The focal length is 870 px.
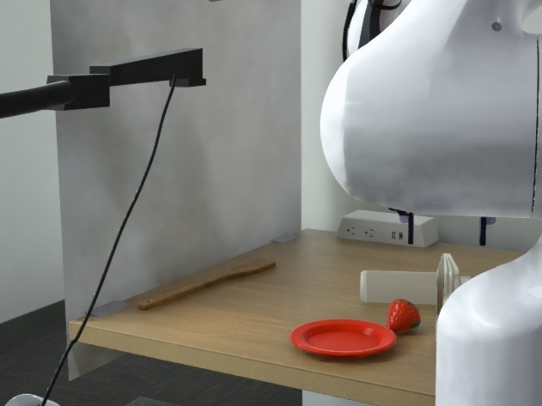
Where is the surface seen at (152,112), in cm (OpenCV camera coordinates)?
(-18.9, -14.3, 137.9)

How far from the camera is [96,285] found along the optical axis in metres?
1.297

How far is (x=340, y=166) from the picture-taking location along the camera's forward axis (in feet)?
1.697

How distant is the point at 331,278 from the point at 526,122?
1011 mm

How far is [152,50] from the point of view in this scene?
4.480 feet

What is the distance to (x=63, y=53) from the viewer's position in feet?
3.929

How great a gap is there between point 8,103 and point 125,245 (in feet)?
1.862

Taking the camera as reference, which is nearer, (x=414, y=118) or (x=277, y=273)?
(x=414, y=118)

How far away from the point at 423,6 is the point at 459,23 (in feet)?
0.102

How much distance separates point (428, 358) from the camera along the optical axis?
1.091 metres

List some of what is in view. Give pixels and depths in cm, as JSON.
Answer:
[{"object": "white power strip", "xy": [370, 227], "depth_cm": 171.8}, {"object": "wooden spatula", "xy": [150, 303], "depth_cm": 130.1}, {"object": "toy strawberry", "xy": [401, 312], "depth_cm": 117.5}, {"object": "red plate", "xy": [357, 340], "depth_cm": 114.9}]

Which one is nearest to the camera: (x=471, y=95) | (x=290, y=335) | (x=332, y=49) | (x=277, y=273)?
(x=471, y=95)

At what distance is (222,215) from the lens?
1.581m

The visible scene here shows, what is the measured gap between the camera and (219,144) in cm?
155.4

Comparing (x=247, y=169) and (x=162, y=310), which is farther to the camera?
(x=247, y=169)

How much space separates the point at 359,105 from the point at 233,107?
109.5cm

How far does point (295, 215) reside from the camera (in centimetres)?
182.9

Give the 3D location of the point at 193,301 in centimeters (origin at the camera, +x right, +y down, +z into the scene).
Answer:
(-11.9, 15.2, 134.0)
